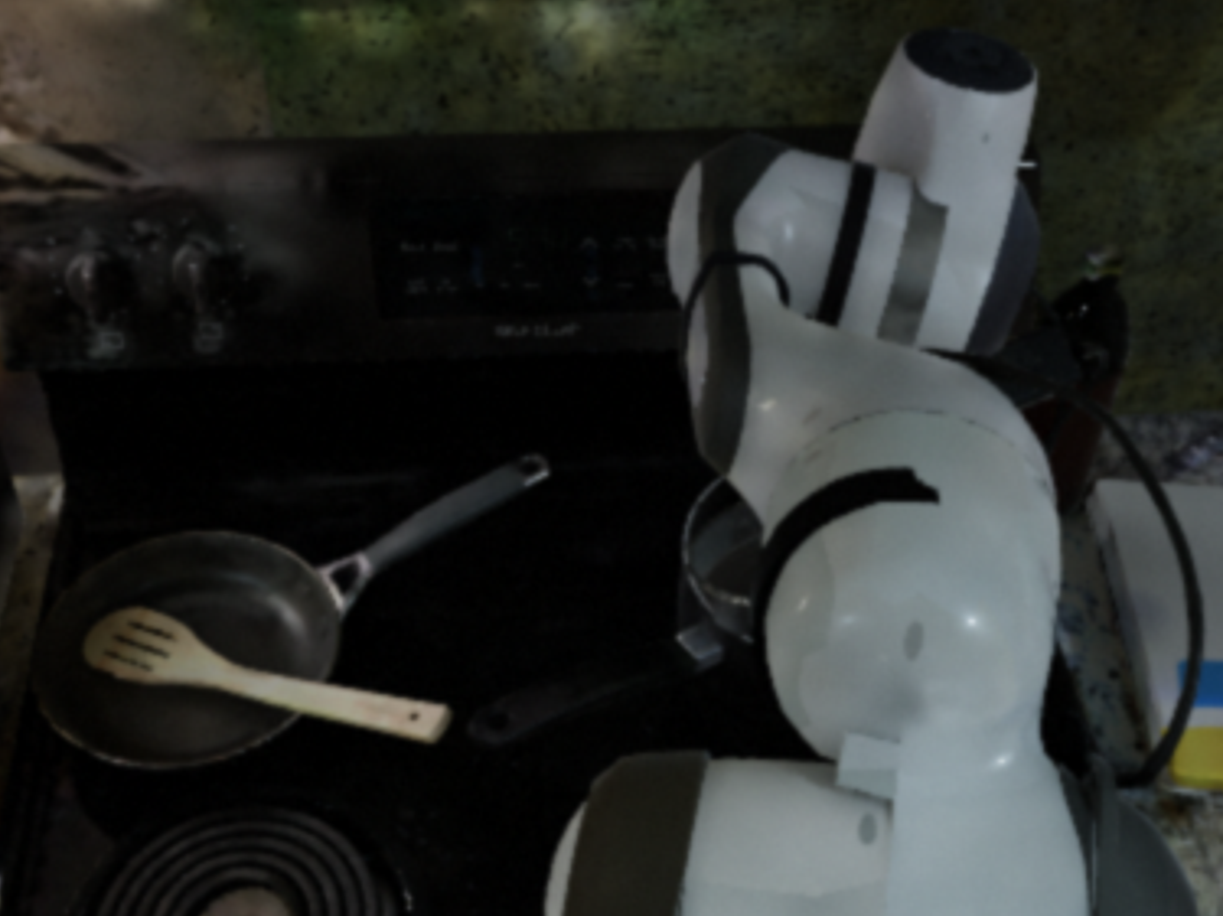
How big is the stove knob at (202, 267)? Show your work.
Actual size ≈ 4.7 cm
Edge pixels: (183, 244), (227, 296)
Apparent size = √((227 - 183)² + (296 - 244)²) = 68 px
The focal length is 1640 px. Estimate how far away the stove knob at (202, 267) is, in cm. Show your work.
Distance from the camera = focal length × actual size / apparent size = 1640 × 4.7 / 68 = 113.4 cm
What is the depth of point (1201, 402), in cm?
149.5
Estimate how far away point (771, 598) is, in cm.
56.4
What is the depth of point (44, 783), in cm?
113.1
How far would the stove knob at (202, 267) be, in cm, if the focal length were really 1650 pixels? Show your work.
Distance from the camera = focal length × actual size / apparent size = 1650 × 4.7 / 68 = 114.0 cm
